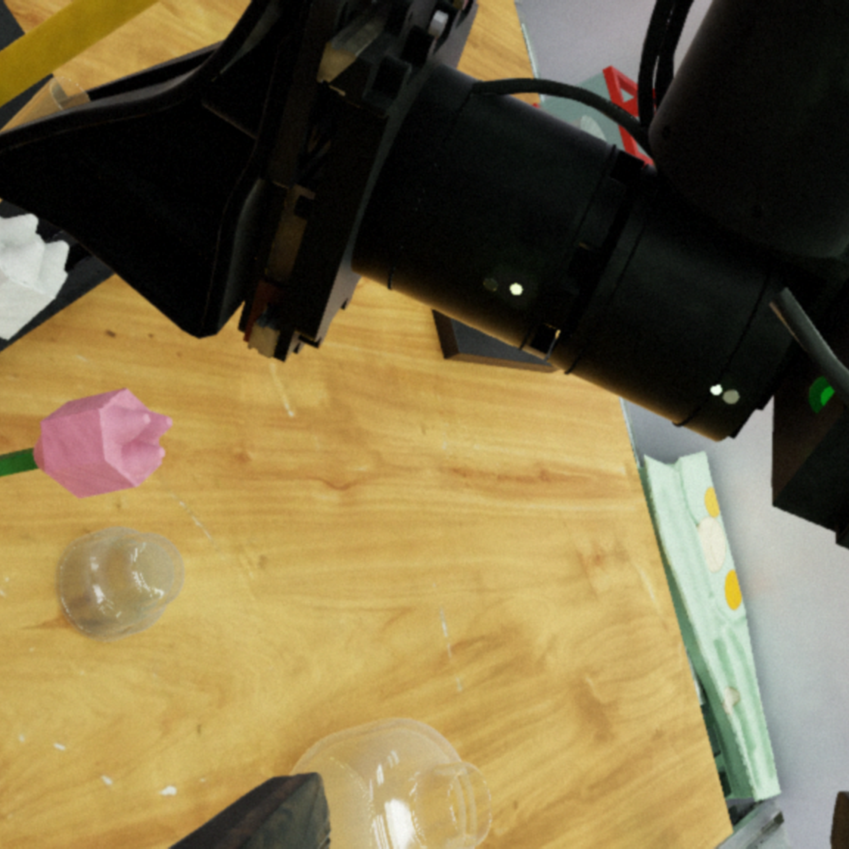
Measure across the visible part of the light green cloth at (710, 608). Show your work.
Physical size ≈ 25.7 cm
Opposite edges: (672, 463), (761, 800)
Apparent size = sqrt((761 - 672)^2 + (800 - 463)^2) = 349 px
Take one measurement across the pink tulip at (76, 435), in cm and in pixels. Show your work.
Physical size ≈ 2.1 cm
Opposite edges: (68, 401), (91, 496)
Apparent size = sqrt((91 - 68)^2 + (496 - 401)^2) = 98 px
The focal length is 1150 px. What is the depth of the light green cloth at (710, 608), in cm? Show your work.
Distance = focal length * physical size / apparent size = 1150 * 25.7 / 349 = 84.7 cm
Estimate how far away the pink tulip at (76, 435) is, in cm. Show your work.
Distance = focal length * physical size / apparent size = 1150 * 2.1 / 98 = 24.6 cm
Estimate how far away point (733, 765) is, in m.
0.859
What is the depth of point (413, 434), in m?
0.605
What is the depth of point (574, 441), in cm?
77.1
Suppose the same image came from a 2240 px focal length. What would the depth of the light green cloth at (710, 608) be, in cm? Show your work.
Distance = focal length * physical size / apparent size = 2240 * 25.7 / 349 = 165.0 cm
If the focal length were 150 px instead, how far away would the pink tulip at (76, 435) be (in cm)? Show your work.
Distance = focal length * physical size / apparent size = 150 * 2.1 / 98 = 3.2 cm
